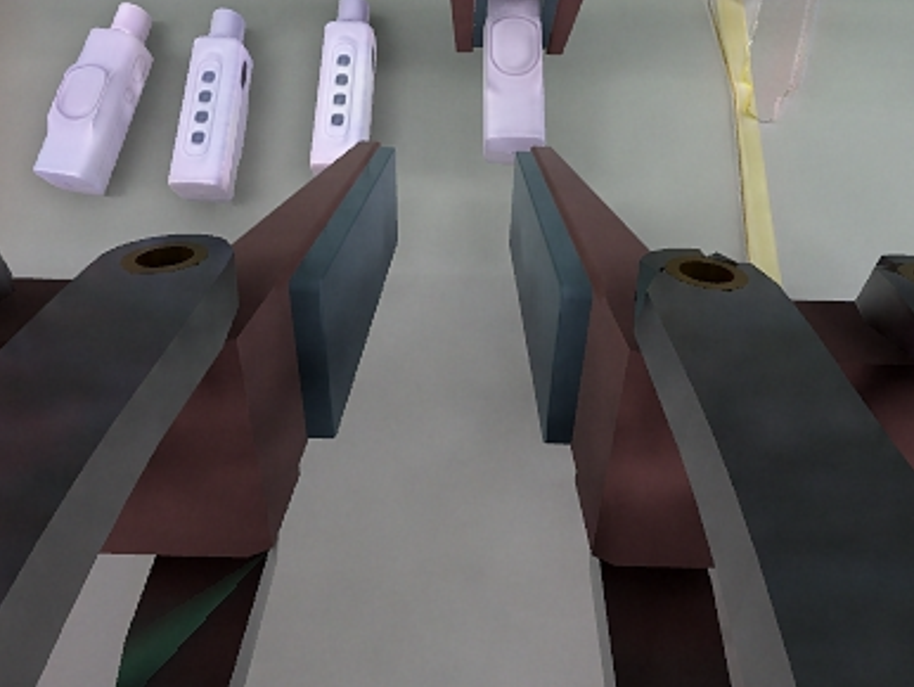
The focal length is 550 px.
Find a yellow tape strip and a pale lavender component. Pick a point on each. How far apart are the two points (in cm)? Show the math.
Yellow tape strip: pixel (728, 24), depth ≈ 17.4 cm
Pale lavender component: pixel (81, 136), depth ≈ 14.5 cm
Gap in the image plane ≈ 18.8 cm
Depth gap = 17.4 - 14.5 = 2.9 cm
Distance = √(gap in the image plane² + depth gap²) = √(18.8² + 2.9²) = 19.0 cm
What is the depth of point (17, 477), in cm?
2.2
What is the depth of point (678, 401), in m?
0.03
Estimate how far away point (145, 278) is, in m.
0.04
